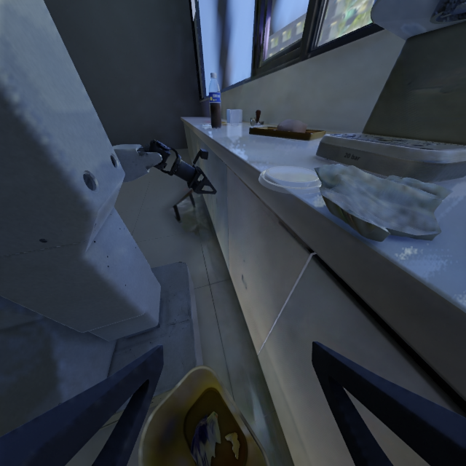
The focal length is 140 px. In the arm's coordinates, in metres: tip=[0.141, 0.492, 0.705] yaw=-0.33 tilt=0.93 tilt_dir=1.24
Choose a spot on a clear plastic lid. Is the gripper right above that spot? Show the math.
Clear plastic lid: at (290, 182)
Where the gripper would land: (232, 395)
Offset right in the image ≈ 0.068 m
Offset up in the image ≈ 0.151 m
Image right, in the arm's axes = (cos(yaw), sin(yaw)) = (cos(-0.33), sin(-0.33)) = (0.946, -0.324)
Image up, in the arm's axes = (-sin(yaw), cos(yaw)) = (0.324, 0.946)
Move = offset right · image right + offset up · image up = 0.068 · (0.946, -0.324) + 0.151 · (0.324, 0.946) = (0.113, 0.121) m
New position = tip + move = (0.141, 0.492) + (0.113, 0.121) = (0.254, 0.613) m
Distance to move = √(0.113² + 0.121²) = 0.166 m
Lined up (within 0.02 m)? 0.166 ≥ 0.02, so no
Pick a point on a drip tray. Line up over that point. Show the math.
Drip tray: at (384, 140)
Where the gripper would land: (232, 395)
Offset right in the image ≈ 0.237 m
Offset up in the image ≈ 0.246 m
Image right, in the arm's axes = (cos(yaw), sin(yaw)) = (cos(-0.33), sin(-0.33)) = (0.946, -0.324)
Image up, in the arm's axes = (-sin(yaw), cos(yaw)) = (0.324, 0.946)
Move = offset right · image right + offset up · image up = 0.237 · (0.946, -0.324) + 0.246 · (0.324, 0.946) = (0.304, 0.156) m
New position = tip + move = (0.141, 0.492) + (0.304, 0.156) = (0.445, 0.648) m
Distance to move = √(0.304² + 0.156²) = 0.342 m
Lined up before moving (within 0.02 m)? 0.342 ≥ 0.02, so no
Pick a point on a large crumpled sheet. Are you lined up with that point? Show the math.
Large crumpled sheet: at (403, 209)
Where the gripper would land: (232, 395)
Offset right in the image ≈ 0.138 m
Offset up in the image ≈ 0.083 m
Image right, in the arm's axes = (cos(yaw), sin(yaw)) = (cos(-0.33), sin(-0.33)) = (0.946, -0.324)
Image up, in the arm's axes = (-sin(yaw), cos(yaw)) = (0.324, 0.946)
Move = offset right · image right + offset up · image up = 0.138 · (0.946, -0.324) + 0.083 · (0.324, 0.946) = (0.157, 0.034) m
New position = tip + move = (0.141, 0.492) + (0.157, 0.034) = (0.298, 0.526) m
Distance to move = √(0.157² + 0.034²) = 0.161 m
Lined up (within 0.02 m)? 0.161 ≥ 0.02, so no
